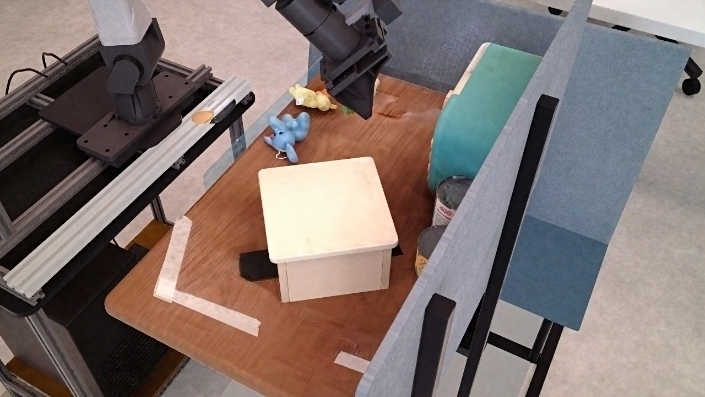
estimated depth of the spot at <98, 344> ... 109 centimeters.
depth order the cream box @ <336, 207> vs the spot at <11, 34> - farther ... The spot at <11, 34>.
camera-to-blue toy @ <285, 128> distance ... 99 centimeters.
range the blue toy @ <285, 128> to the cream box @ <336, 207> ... 24 centimeters.
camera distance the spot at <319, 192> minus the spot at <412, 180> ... -16 centimeters.
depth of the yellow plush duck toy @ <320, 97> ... 106 centimeters.
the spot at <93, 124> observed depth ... 101 centimeters.
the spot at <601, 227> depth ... 113 centimeters.
